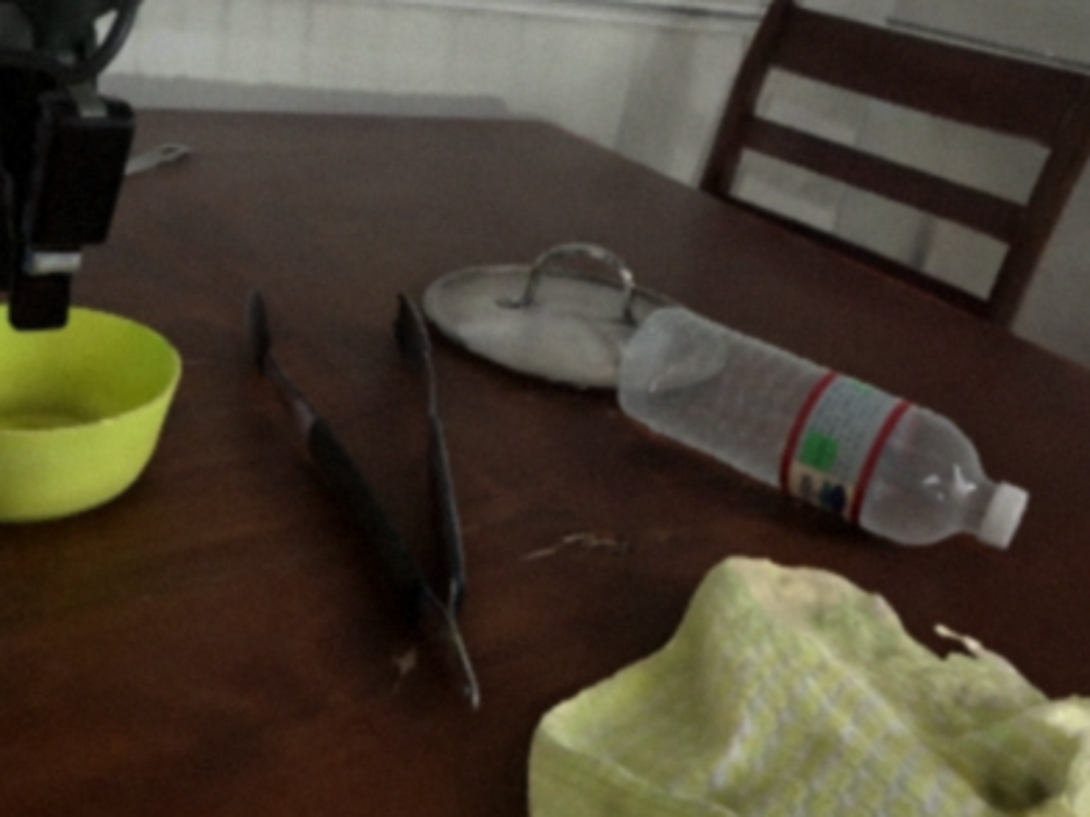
**Question:** Identify whichever of the plastic water bottle located at (827,465) and the chair located at (1005,106) lies farther from the camera.
**Answer:** the chair

**Question:** Actual length of the plastic water bottle located at (827,465), please. In centimetres, please.
**Answer:** approximately 18.0 centimeters

**Question:** How broad is the plastic water bottle located at (827,465), in centimetres?
**Answer:** approximately 6.1 centimeters

